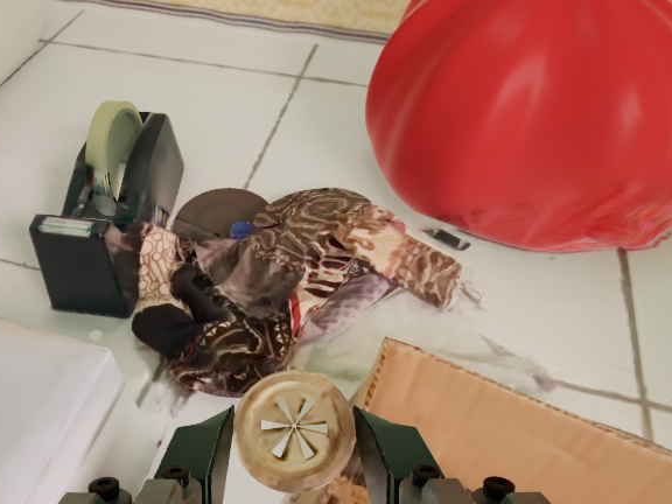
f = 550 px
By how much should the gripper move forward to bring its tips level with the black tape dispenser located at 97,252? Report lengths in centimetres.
18.3
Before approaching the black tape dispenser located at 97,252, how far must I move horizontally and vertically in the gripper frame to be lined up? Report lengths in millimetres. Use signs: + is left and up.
122, 33
